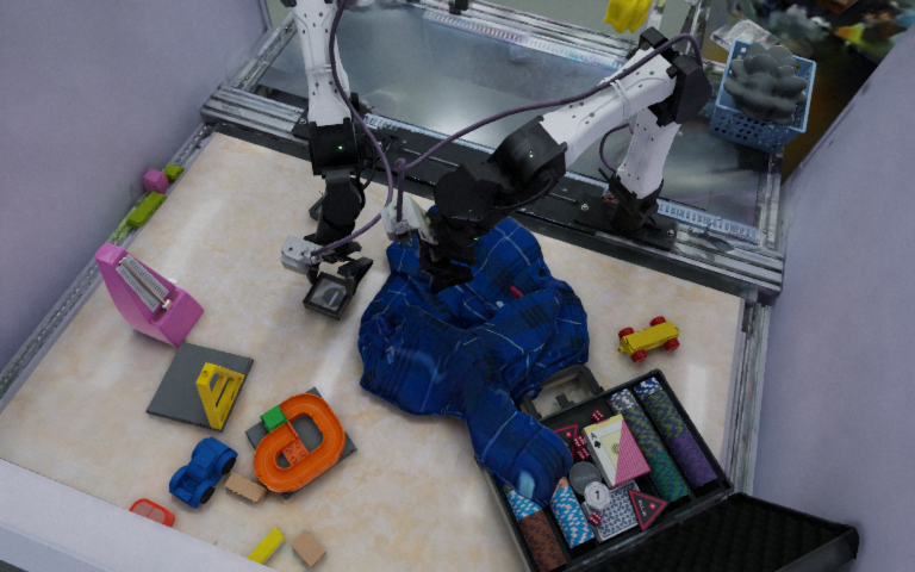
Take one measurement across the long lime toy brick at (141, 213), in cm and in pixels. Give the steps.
Real size ≈ 8.2 cm
Edges: (131, 226), (159, 194)
Size in pixels = sqrt((159 - 131)^2 + (226 - 194)^2) = 43 px
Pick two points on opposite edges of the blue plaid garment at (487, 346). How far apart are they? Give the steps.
Real size ≈ 33.4 cm
Edges: (438, 415), (547, 265)
Size in pixels = sqrt((547 - 438)^2 + (415 - 265)^2) = 185 px
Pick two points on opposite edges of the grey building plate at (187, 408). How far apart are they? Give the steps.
Real size ≈ 12.6 cm
Edges: (183, 422), (215, 350)
Size in pixels = sqrt((215 - 183)^2 + (422 - 350)^2) = 79 px
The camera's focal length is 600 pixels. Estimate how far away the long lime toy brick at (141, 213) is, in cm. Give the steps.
Distance = focal length * real size / size in pixels = 600 * 8.2 / 43 = 114.4 cm
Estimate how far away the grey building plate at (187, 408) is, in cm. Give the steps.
Distance = focal length * real size / size in pixels = 600 * 12.6 / 79 = 95.7 cm
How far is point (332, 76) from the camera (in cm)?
89.0
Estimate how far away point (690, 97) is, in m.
0.81
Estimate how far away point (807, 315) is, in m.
1.00
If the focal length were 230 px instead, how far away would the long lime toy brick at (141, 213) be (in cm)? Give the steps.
Distance = focal length * real size / size in pixels = 230 * 8.2 / 43 = 43.9 cm
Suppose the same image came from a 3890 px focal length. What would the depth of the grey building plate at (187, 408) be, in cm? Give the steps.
Distance = focal length * real size / size in pixels = 3890 * 12.6 / 79 = 620.4 cm
